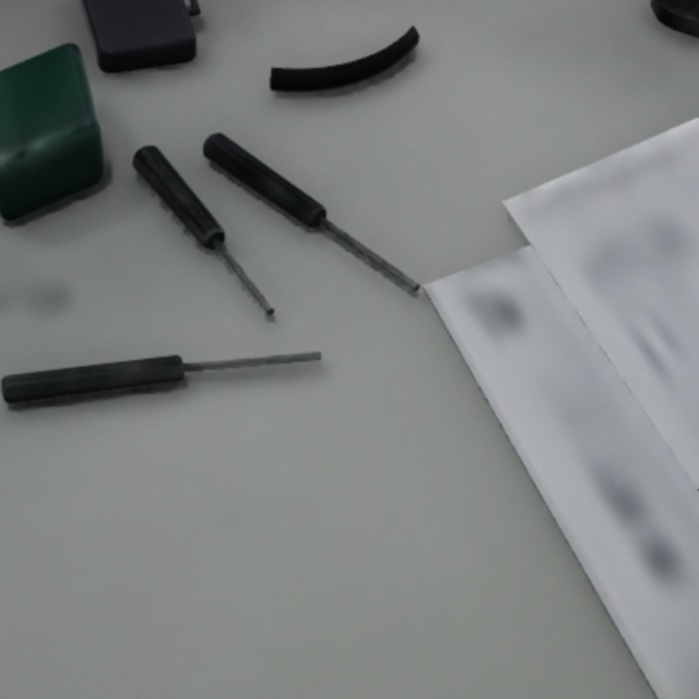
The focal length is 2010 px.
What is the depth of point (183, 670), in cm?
44.3
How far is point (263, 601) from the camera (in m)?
0.456
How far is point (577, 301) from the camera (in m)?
0.517
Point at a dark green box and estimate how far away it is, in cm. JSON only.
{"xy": [13, 126], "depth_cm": 54.5}
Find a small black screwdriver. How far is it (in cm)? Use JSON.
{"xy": [225, 154], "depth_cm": 55.6}
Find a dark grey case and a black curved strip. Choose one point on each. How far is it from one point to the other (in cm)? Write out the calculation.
Dark grey case: at (139, 21), depth ≈ 59.8 cm
Black curved strip: at (367, 70), depth ≈ 58.4 cm
Difference in the image plane ≈ 6.9 cm
Depth difference = 59.8 − 58.4 = 1.4 cm
Distance = √(difference in the image plane² + depth difference²) = √(6.9² + 1.4²) = 7.0 cm
